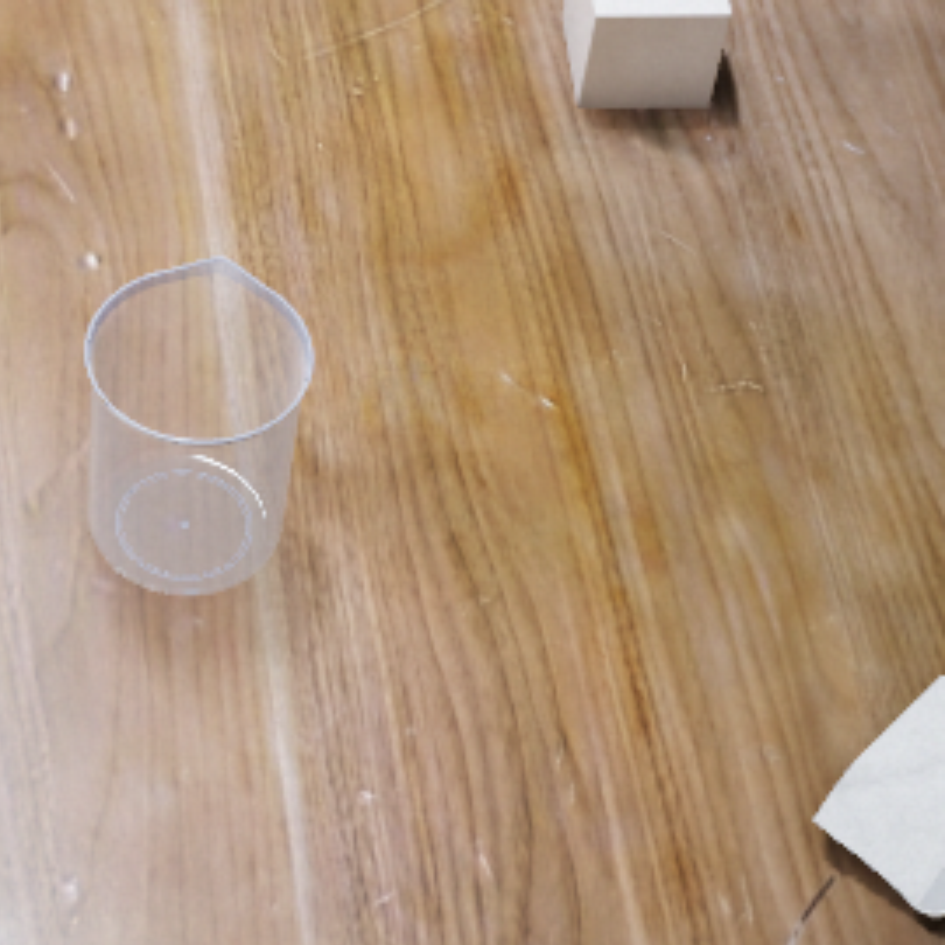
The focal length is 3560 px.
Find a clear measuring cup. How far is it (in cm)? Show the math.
Location: (201, 348)
Opposite edges: (197, 262), (204, 594)
Size in the image = sqrt((204 - 197)^2 + (594 - 262)^2) = 332 px
True size: about 11.5 cm
Depth = focal length * true size / size in the image = 3560 * 11.5 / 332 = 123.3 cm
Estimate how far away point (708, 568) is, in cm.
125.0
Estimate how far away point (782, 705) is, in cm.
121.5
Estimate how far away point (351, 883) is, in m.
1.17
